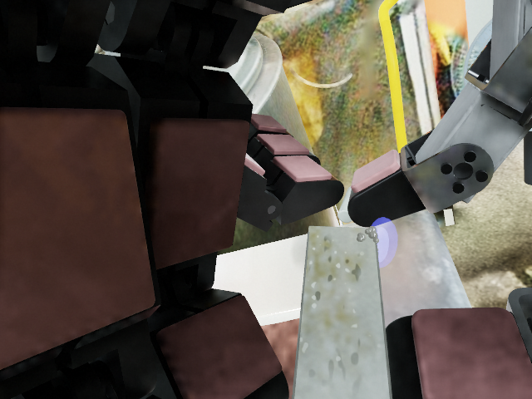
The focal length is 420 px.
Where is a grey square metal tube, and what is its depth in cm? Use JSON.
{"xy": [353, 288], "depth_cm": 11.0}
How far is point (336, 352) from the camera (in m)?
0.095
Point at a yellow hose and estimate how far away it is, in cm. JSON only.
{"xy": [394, 74], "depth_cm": 71.3}
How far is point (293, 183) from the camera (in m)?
0.182
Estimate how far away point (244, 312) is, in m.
0.094
